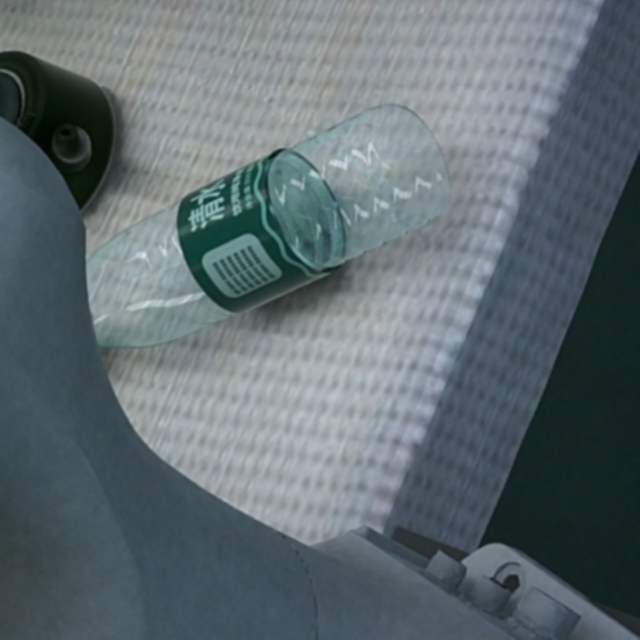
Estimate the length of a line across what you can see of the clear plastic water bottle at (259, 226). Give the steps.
True span ≈ 6.1 cm
Endpoints: (232, 171), (291, 290)
Apparent span = √((291 − 232)² + (290 − 171)²) = 133 px
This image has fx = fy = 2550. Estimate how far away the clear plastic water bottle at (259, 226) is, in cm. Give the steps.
Depth = focal length × true span ÷ apparent span = 2550 × 6.1 ÷ 133 = 117.0 cm
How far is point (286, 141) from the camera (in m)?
1.245
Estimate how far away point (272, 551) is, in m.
0.901
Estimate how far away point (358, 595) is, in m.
0.925
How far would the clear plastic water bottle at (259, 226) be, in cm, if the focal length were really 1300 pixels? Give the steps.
Depth = focal length × true span ÷ apparent span = 1300 × 6.1 ÷ 133 = 59.6 cm
